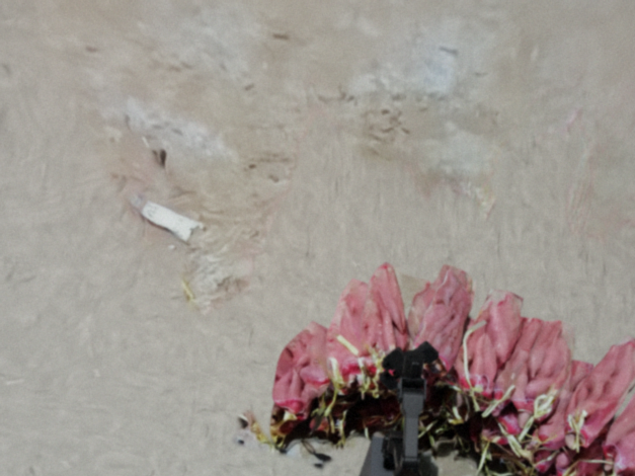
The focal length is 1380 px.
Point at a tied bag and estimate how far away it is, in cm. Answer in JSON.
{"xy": [477, 344], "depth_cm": 422.1}
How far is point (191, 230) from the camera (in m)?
4.91
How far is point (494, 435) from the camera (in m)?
4.42
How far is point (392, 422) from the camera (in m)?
4.50
